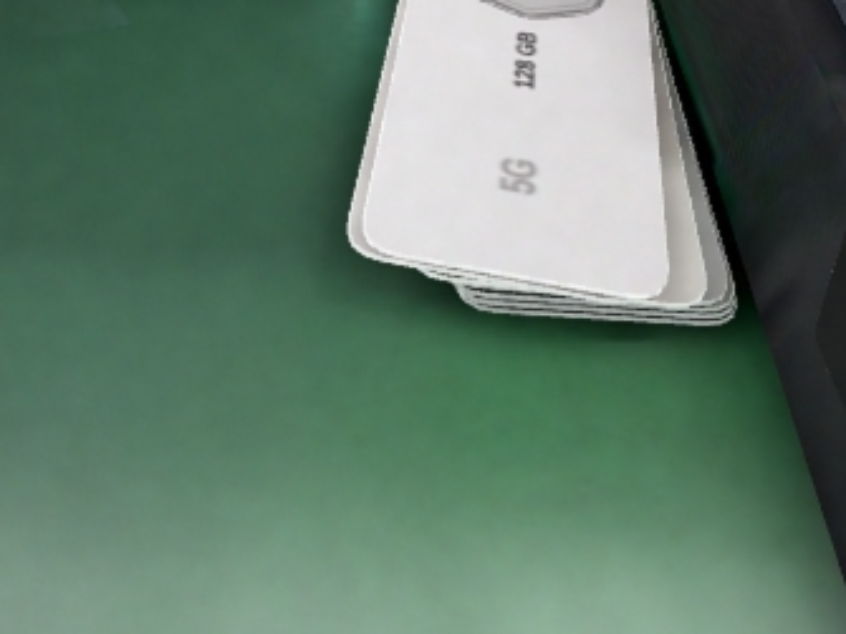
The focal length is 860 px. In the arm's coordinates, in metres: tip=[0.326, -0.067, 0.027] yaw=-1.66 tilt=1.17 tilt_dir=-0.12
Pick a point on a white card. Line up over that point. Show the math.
White card: at (574, 155)
Spot straight below the gripper: (336, 595)
Offset right in the image: about 0.063 m
Offset up in the image: about 0.107 m
Image right, in the arm's axes = (cos(yaw), sin(yaw)) = (cos(-1.66), sin(-1.66)) = (-0.089, -0.996)
Image up, in the arm's axes = (-sin(yaw), cos(yaw)) = (0.996, -0.089)
Move = offset right * image right + offset up * image up = 0.063 * (-0.089, -0.996) + 0.107 * (0.996, -0.089) = (0.101, -0.072) m
New position = tip + move = (0.326, -0.067) + (0.101, -0.072) = (0.427, -0.139) m
Length of the move = sqrt(0.101^2 + (-0.072)^2) = 0.124 m
Lined up before the move (within 0.02 m)? 0.124 >= 0.02, so no
